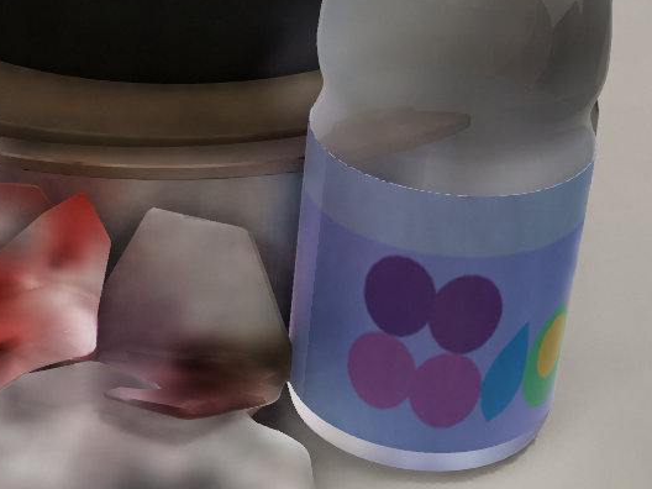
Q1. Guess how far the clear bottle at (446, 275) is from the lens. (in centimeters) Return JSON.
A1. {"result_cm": 34.6}

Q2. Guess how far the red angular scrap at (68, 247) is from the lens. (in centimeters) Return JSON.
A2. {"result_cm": 35.6}

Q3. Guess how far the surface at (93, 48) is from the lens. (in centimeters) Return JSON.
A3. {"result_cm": 39.2}

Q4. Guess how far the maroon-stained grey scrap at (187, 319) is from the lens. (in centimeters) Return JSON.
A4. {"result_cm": 37.4}

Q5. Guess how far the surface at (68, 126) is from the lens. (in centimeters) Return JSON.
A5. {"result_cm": 37.5}

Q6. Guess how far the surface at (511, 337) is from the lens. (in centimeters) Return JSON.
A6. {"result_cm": 35.8}

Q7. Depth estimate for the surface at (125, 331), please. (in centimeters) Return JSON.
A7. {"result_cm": 37.4}

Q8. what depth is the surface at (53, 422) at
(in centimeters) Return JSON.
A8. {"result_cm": 36.9}

